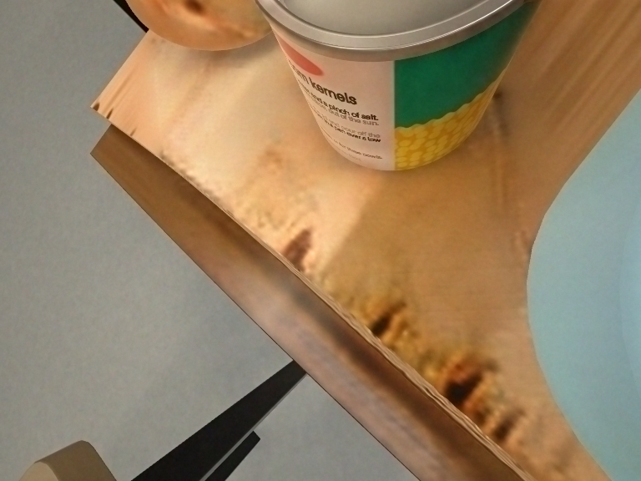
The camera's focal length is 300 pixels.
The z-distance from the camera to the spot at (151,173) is 5.7 inches.
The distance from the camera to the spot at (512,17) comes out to 1.9 inches.
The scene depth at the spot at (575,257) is 0.8 inches.
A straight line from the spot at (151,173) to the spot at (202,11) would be 3.0 inches long.
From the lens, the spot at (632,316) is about 0.6 inches away.
